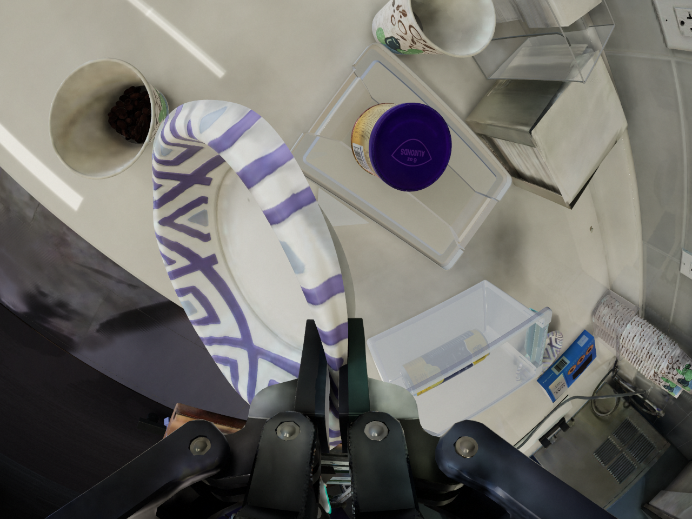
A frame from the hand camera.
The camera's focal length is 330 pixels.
The z-distance from the camera to the blue biscuit box seen at column 575, row 362 is 717 millimetres.
The surface at column 120, row 279 lies at roughly 1143 millimetres from the camera.
The camera is separated from the surface at column 411, row 415 by 73 millimetres.
The surface at column 411, row 415 and the blue biscuit box seen at column 575, row 362 sit about 918 millimetres from each other.
The surface at column 364, row 23 lies at a distance from the surface at column 120, row 279 of about 1319 millimetres.
Measured from the camera, the surface at column 34, row 79 is 200 millimetres away.
In camera coordinates, the surface at column 408, row 131 has a depth of 287 millimetres.
